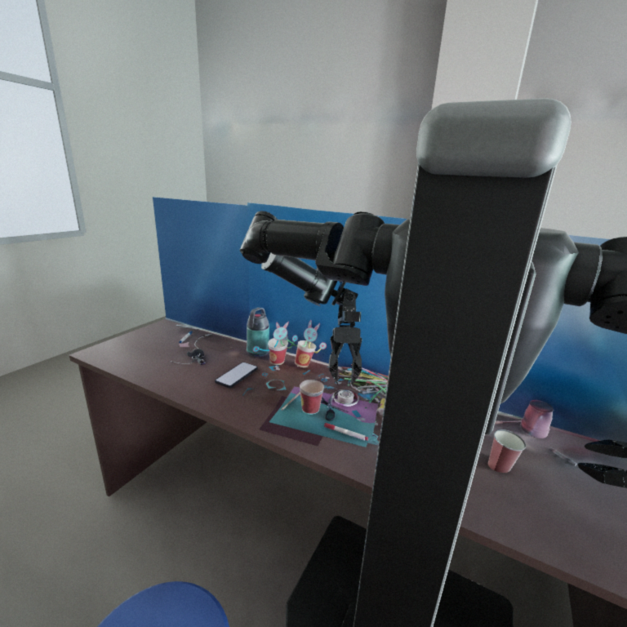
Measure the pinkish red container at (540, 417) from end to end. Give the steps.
Real size ≈ 10.8 cm
Edges: (531, 436), (543, 401)
Apparent size = √((543 − 531)² + (436 − 401)²) = 37 px
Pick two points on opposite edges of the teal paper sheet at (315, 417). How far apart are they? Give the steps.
Real size ≈ 31.2 cm
Edges: (273, 409), (373, 430)
Apparent size = √((373 − 273)² + (430 − 409)²) = 102 px
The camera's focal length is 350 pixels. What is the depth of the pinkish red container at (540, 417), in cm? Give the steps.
Distance from the camera = focal length × real size / apparent size = 350 × 10.8 / 37 = 102.2 cm
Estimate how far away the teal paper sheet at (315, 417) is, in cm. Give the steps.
Distance from the camera = focal length × real size / apparent size = 350 × 31.2 / 102 = 107.1 cm
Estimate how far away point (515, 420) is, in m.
1.112
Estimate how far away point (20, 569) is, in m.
1.327
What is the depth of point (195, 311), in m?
1.645
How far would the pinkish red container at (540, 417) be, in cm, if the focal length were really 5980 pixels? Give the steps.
Distance from the camera = focal length × real size / apparent size = 5980 × 10.8 / 37 = 1745.5 cm
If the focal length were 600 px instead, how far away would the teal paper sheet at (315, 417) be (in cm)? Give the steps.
Distance from the camera = focal length × real size / apparent size = 600 × 31.2 / 102 = 183.5 cm
